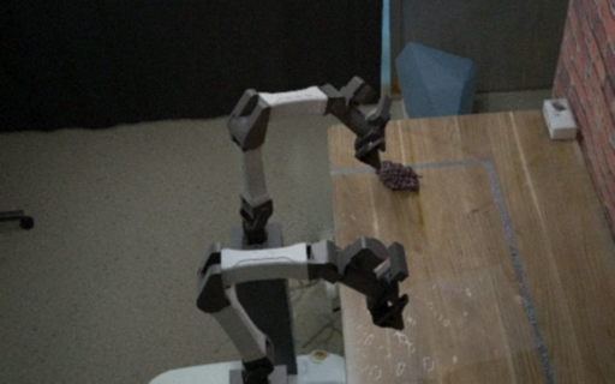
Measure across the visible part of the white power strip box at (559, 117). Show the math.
Actual size ≈ 8.0 cm
Edges: (546, 122), (572, 114)
Apparent size = √((572 − 546)² + (122 − 114)²) = 27 px
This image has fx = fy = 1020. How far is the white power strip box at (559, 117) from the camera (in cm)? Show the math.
Distance from the camera = focal length × actual size / apparent size = 1020 × 8.0 / 27 = 302.2 cm
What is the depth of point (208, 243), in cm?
401.8
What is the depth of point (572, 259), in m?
2.682
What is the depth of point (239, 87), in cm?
445.0
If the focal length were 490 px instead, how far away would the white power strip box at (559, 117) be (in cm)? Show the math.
Distance from the camera = focal length × actual size / apparent size = 490 × 8.0 / 27 = 145.2 cm
